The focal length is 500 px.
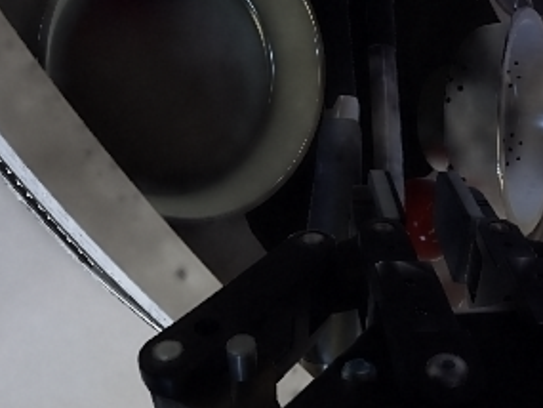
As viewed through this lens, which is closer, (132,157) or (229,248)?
(132,157)

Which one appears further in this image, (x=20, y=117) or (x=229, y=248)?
(x=229, y=248)

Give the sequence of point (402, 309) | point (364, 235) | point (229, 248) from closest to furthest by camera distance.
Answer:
point (402, 309)
point (364, 235)
point (229, 248)

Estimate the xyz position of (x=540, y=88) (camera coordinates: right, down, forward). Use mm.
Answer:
(139, -58, 226)

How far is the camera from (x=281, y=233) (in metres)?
0.19

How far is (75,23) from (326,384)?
4.80 inches

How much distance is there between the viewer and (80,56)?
13.8 centimetres

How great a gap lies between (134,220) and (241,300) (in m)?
0.04

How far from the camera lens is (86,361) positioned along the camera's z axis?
42.7cm

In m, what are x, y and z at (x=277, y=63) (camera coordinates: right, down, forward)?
(0.002, -0.051, 0.176)

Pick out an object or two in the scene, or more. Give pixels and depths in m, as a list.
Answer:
- small colander (486, 107): 0.168 m

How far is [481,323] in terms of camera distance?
0.09 meters

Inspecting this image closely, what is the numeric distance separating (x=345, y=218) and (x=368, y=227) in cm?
4.4

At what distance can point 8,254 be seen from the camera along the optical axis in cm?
37.8

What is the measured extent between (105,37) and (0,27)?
0.165 ft

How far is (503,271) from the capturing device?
9.9 cm

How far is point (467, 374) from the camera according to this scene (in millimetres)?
67

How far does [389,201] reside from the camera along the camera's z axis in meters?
0.14
